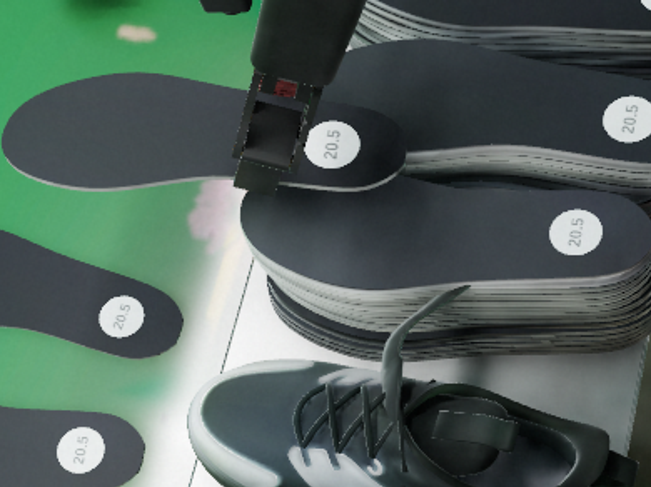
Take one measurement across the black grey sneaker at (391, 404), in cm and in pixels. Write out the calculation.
Actual size ≈ 23.1 cm
Edges: (235, 368), (639, 463)
Apparent size = √((639 − 235)² + (463 − 368)²) = 415 px
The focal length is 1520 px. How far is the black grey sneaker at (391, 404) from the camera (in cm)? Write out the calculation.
Depth = focal length × actual size / apparent size = 1520 × 23.1 / 415 = 84.6 cm
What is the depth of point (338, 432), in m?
0.803
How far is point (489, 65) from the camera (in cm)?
86.5
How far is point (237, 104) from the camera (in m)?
0.847
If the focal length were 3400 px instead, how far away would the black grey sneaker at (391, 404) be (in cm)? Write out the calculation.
Depth = focal length × actual size / apparent size = 3400 × 23.1 / 415 = 189.3 cm
